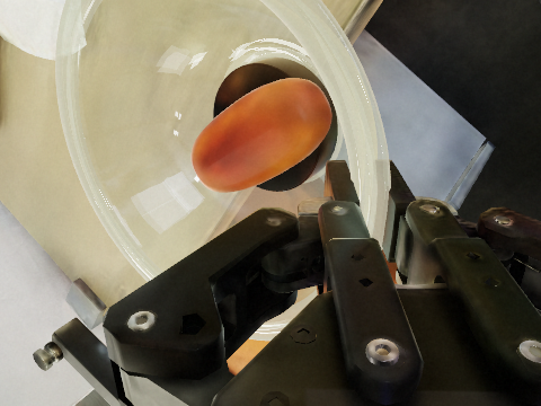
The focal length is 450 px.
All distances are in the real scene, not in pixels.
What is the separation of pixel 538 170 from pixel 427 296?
917 mm

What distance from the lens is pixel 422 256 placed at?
115 mm

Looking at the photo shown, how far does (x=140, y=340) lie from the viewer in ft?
0.273

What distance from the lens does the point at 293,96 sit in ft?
0.608

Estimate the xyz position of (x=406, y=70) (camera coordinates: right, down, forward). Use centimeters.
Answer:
(26.8, -26.1, 88.3)

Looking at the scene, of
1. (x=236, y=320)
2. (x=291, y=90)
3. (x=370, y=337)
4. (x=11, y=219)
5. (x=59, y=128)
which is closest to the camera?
(x=370, y=337)

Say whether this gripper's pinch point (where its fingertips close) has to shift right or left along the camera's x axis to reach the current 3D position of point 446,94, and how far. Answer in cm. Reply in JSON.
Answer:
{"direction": "right", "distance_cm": 32.5}

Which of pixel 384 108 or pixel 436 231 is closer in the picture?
pixel 436 231

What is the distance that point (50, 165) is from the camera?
481 millimetres

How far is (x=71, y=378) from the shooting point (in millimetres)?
533

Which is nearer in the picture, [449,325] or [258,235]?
[449,325]

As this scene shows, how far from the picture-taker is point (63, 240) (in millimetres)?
531

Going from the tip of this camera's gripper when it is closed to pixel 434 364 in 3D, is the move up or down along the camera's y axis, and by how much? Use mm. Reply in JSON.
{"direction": "down", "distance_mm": 36}

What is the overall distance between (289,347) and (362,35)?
2.935 ft

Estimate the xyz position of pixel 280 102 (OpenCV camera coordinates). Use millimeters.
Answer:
(4, -42, 188)

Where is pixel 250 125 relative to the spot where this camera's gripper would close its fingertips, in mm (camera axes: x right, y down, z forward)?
(-42, -27, 28)

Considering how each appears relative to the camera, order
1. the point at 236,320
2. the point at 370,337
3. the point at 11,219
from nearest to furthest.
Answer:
the point at 370,337, the point at 236,320, the point at 11,219

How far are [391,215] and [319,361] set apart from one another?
7.1 cm

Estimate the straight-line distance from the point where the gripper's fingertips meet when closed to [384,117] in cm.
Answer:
56.8

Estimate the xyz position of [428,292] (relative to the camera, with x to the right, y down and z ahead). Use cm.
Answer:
(3.5, 2.0, 9.9)

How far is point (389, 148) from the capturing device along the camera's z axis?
651mm

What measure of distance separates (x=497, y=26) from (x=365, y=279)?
0.889 metres

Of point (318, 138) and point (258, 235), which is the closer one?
point (258, 235)

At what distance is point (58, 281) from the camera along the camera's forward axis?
0.597m

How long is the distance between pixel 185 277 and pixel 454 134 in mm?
795

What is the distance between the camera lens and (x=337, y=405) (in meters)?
0.073
